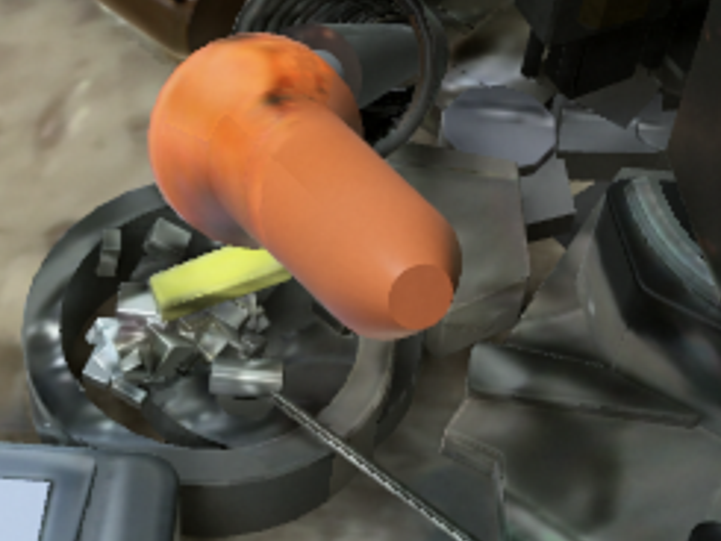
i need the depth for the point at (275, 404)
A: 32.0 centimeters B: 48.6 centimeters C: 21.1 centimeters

A

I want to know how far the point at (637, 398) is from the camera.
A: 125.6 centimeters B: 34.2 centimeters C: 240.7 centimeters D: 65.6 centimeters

B

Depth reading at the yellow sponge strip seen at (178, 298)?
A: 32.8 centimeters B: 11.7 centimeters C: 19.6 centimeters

A

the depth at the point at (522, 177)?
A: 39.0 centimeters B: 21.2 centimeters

A

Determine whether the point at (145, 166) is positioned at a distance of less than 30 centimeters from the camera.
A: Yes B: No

B

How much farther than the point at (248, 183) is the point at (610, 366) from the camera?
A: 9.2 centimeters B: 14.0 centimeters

B

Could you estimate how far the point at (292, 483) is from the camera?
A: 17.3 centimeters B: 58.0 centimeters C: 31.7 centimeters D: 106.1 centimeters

C

